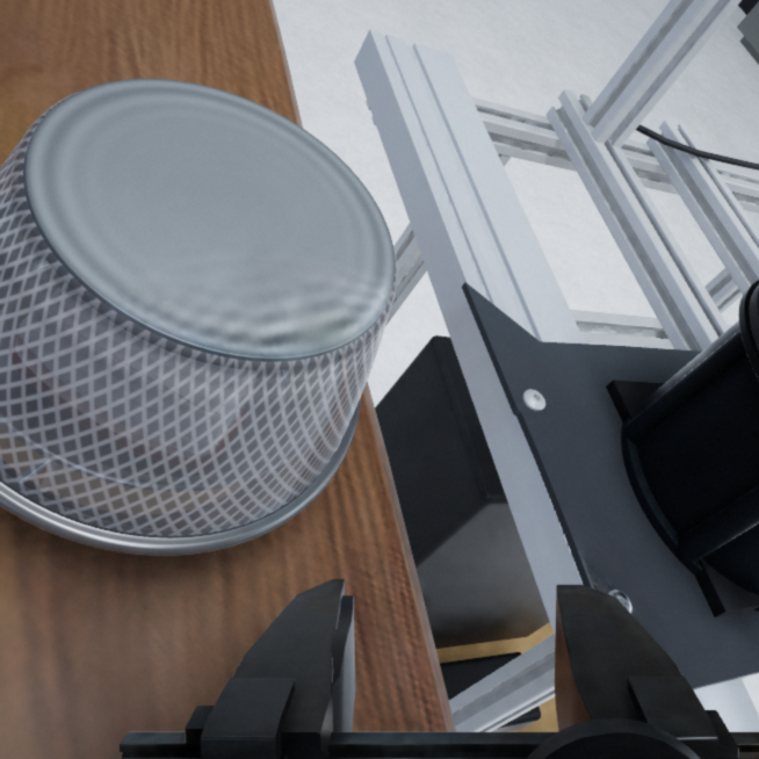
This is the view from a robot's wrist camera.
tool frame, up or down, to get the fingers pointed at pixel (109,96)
Up.
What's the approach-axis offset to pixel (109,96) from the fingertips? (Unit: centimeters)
2.0 centimeters.
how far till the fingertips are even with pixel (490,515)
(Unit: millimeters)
340 millimeters.
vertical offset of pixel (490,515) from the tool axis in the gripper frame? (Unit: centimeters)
Down: 8.8 centimeters.
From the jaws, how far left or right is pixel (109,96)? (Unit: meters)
Left: 0.075 meters.
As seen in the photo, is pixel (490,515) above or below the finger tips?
Above.
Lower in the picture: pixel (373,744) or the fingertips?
Pixel (373,744).
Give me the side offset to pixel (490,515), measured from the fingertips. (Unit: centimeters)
Right: 2.7 centimeters.
